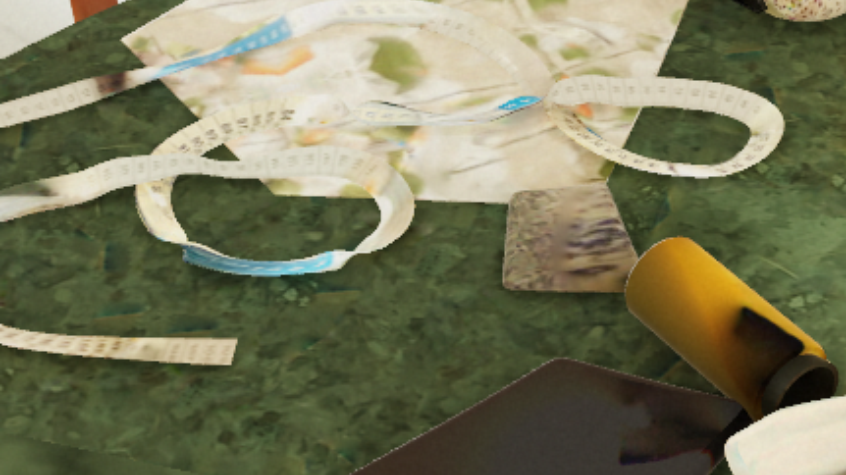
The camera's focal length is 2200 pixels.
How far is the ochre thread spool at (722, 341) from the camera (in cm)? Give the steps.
Real size ≈ 4.9 cm
Edges: (698, 370), (761, 298)
Size in pixels = √((761 - 698)² + (370 - 298)²) = 96 px
Distance = focal length × real size / size in pixels = 2200 × 4.9 / 96 = 112.3 cm
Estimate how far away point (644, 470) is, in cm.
106.2
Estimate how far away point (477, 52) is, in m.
1.35
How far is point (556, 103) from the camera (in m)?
1.30
